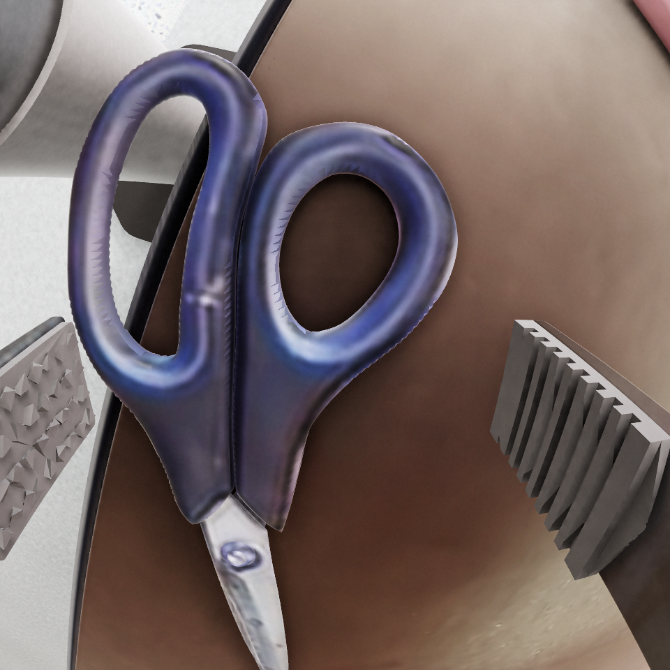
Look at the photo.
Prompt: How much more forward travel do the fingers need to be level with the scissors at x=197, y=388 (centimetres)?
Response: 1.1 centimetres

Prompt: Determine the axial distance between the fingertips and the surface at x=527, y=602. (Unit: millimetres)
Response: 15 millimetres

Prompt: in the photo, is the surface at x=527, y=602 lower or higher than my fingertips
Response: lower

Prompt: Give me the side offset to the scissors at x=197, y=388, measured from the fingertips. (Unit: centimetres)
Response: 2.1 centimetres left

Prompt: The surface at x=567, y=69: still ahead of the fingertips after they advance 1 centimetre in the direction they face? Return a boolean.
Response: true

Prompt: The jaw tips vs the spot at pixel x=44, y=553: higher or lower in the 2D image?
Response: higher

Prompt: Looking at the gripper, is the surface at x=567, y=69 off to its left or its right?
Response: right

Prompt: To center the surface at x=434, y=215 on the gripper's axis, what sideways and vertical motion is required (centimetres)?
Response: 2.7 centimetres right and 2.8 centimetres up

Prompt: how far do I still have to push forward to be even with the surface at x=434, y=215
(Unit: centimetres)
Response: 1.4 centimetres

